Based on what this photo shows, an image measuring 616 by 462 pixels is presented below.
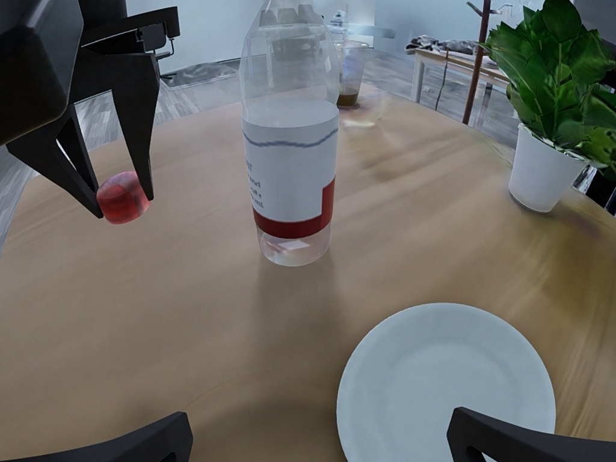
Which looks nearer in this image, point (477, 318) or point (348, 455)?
point (348, 455)

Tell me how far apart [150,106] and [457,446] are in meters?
0.173

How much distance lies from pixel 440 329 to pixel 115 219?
22.3 cm

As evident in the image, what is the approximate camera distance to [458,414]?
7.6cm

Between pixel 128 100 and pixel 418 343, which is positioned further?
pixel 418 343

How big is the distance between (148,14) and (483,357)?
10.65 inches

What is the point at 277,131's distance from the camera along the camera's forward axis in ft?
0.521

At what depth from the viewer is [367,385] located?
0.163 meters

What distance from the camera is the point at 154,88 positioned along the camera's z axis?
101 mm

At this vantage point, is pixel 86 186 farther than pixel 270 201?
No

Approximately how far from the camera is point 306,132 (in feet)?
0.529

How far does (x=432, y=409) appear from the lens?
15.2cm

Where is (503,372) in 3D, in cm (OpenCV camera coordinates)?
(13.8, 10.0, 16.4)

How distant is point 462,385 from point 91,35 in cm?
26.9

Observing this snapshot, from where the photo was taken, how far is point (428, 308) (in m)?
0.196

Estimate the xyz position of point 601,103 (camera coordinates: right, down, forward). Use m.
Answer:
(0.284, -0.123, 0.168)

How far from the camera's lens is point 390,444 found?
0.451 feet
